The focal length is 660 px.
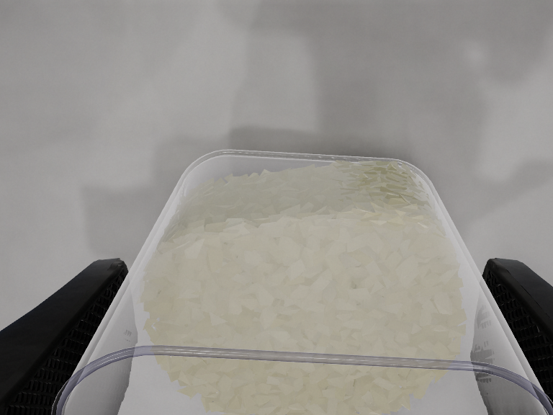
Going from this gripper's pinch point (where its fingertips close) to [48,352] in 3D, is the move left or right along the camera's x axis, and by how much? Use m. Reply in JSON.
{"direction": "left", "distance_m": 0.037}

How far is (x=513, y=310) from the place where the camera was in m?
0.107

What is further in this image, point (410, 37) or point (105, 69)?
point (105, 69)

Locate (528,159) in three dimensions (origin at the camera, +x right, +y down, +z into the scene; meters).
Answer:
(0.061, -0.012, 0.159)

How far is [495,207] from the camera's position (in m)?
0.166

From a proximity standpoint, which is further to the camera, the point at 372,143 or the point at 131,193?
the point at 131,193

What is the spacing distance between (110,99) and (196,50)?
0.030 m

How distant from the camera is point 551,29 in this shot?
14.7cm

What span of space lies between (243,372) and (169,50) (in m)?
0.086

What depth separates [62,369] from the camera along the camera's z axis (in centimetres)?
9.7

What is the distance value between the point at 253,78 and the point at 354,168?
43 millimetres

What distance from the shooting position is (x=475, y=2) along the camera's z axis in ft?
0.488

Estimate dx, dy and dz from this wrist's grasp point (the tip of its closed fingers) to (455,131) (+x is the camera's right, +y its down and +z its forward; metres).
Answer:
(0.038, -0.036, 0.032)

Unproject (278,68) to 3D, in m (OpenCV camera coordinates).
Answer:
(0.000, -0.035, 0.167)

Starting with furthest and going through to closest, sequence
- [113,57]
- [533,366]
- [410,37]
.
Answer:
1. [113,57]
2. [410,37]
3. [533,366]

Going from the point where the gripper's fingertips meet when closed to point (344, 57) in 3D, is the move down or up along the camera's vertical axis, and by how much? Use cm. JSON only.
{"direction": "up", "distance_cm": 5.4}

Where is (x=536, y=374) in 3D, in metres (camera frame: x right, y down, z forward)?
(0.039, 0.025, 0.099)

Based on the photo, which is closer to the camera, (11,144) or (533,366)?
(533,366)

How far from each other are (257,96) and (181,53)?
23 mm

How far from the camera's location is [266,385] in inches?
5.43

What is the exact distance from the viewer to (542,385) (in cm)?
9.7

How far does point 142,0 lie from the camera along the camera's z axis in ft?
0.557

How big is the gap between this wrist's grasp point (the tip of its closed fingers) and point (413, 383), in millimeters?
32

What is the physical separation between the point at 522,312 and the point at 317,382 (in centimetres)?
5.1

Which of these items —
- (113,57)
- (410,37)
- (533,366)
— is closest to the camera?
(533,366)

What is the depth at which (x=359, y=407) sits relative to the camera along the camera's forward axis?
14.2 centimetres
